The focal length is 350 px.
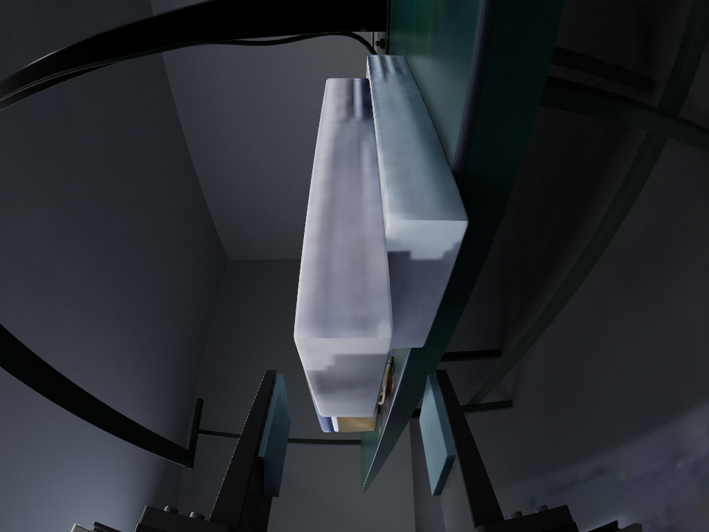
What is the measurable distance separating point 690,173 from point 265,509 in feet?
3.125

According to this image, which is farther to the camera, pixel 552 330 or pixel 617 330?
pixel 552 330

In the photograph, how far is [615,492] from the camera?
26.14 inches

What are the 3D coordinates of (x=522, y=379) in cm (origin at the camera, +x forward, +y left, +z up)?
(141.3, -77.6, -52.6)

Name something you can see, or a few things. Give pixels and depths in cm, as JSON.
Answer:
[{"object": "black post", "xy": [73, 59], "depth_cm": 32.0}, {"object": "pack", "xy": [343, 330], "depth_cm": 10.2}]

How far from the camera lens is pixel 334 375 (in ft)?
0.412

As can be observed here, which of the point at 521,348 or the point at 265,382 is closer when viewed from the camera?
the point at 265,382

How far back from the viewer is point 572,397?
100.1 centimetres

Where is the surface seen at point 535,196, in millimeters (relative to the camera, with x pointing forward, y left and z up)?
(1320, -773, 297)

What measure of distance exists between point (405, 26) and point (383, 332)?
0.821 ft

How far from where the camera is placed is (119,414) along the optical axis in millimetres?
1284

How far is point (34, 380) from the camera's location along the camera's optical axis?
80.0cm

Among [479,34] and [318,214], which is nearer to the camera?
[479,34]

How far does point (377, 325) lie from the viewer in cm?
10.3

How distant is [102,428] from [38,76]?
1.448 metres

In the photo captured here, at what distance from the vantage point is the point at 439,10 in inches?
5.26

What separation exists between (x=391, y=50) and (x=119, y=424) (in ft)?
5.894

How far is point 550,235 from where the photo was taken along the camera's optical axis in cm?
121.7
